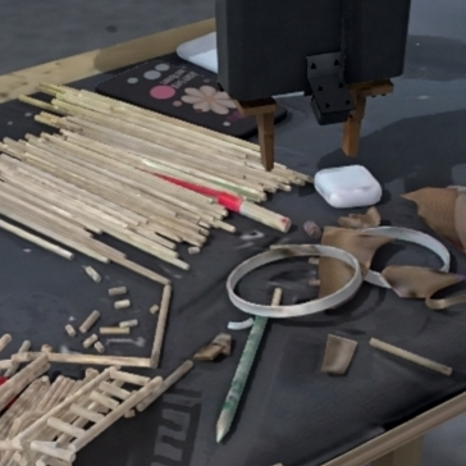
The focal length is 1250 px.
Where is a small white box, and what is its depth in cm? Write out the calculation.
Position in the image: (353, 188)
Opposite edges: (317, 190), (378, 183)
Size in the image = √((378 − 317)² + (190 − 183)²) = 61 px
True size ≈ 4.9 cm
Distance from the camera = focal length × true size / size in the image = 1250 × 4.9 / 61 = 100.4 cm
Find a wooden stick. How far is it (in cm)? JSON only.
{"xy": [200, 211], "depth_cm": 97.0}
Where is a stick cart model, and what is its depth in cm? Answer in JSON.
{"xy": [3, 460], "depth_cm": 67.7}
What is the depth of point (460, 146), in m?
1.086
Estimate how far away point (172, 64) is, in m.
1.229
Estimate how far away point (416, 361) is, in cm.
82.9
